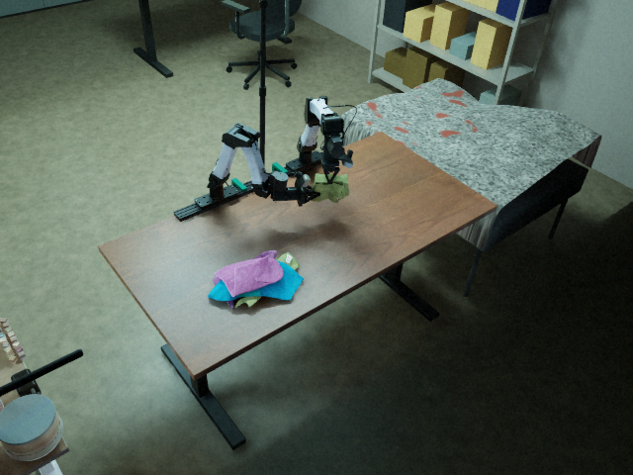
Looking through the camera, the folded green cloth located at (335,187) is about 2.51m away.
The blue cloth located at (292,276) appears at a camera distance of 2.32m.
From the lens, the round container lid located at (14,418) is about 1.71m away.
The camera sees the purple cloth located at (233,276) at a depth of 2.25m.
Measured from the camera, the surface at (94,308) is 3.16m away.
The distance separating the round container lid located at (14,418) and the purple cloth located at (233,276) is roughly 0.86m.
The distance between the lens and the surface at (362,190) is 2.80m.
